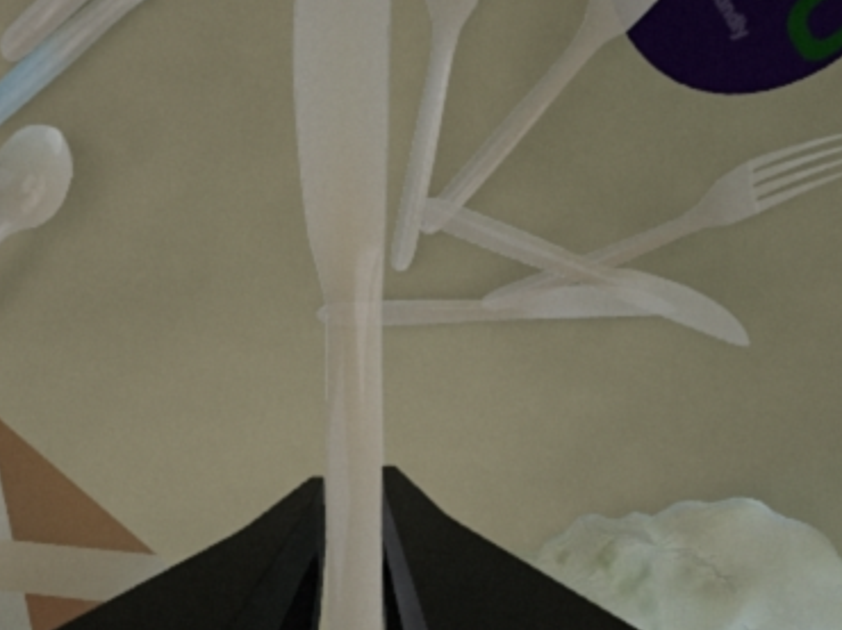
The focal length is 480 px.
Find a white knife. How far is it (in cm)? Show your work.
Location: (358, 142)
Edges: (307, 235), (384, 236)
Size in the image = √((384 − 307)² + (236 − 235)²) = 77 px
True size ≈ 1.4 cm
Depth = focal length × true size / size in the image = 480 × 1.4 / 77 = 8.7 cm
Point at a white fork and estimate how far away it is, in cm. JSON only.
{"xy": [617, 7], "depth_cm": 18.3}
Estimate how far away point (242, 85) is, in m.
0.200
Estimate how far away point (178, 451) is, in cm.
26.5
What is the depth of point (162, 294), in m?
0.234
